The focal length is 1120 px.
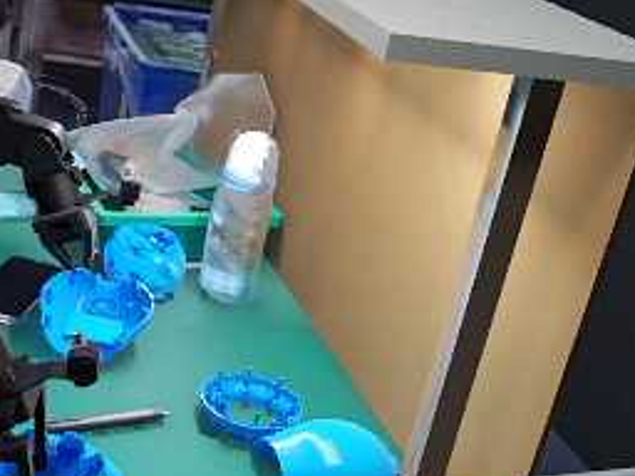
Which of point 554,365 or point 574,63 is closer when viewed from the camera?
point 574,63

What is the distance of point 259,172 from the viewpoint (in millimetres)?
1431

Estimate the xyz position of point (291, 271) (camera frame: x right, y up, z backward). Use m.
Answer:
(-0.038, -0.047, -1.574)

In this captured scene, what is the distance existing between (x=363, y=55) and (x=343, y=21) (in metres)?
0.51

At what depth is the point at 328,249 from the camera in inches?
57.48

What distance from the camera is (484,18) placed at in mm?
945

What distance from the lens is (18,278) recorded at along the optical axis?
1.40m

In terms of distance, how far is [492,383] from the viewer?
1089 mm

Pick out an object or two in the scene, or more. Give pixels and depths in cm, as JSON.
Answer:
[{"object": "translucent bottle", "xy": [241, 224], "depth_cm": 144.8}, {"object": "large blue plastic housing", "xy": [75, 306], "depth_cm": 134.9}, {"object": "blue plastic ring", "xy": [276, 402], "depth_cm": 125.4}]

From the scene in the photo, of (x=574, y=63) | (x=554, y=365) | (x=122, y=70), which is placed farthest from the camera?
(x=122, y=70)

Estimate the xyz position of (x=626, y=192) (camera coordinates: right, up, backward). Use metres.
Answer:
(0.240, 0.036, -0.932)

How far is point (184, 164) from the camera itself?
1.62 m

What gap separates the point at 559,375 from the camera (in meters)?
0.99

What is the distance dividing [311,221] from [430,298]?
346 mm

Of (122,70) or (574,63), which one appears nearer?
(574,63)

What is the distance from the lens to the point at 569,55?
85.9 centimetres

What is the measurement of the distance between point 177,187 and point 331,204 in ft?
0.88

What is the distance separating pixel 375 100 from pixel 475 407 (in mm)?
417
